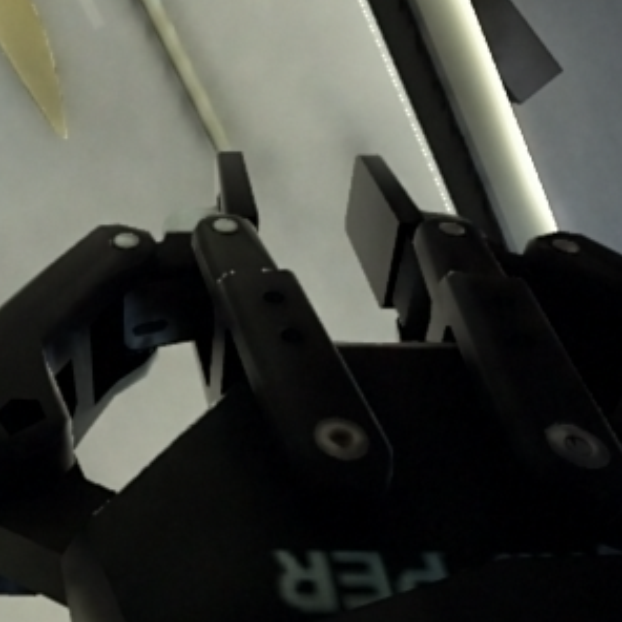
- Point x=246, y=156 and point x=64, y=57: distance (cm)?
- Between point x=246, y=156 and point x=64, y=57, the distance is 6.1 cm.
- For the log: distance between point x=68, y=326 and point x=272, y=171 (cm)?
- Point x=68, y=326 and point x=272, y=171 are 11.8 cm apart.
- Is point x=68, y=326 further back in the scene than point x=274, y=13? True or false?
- False
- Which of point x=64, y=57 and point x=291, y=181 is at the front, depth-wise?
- Looking at point x=64, y=57 and point x=291, y=181, what sits nearer the lens is point x=64, y=57.
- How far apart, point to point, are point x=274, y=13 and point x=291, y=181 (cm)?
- The Euclidean distance from point x=274, y=13 to point x=291, y=181 measures 4.9 cm.
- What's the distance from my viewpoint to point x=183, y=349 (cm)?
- Measured from the camera, point x=183, y=349 is 22.3 cm away.
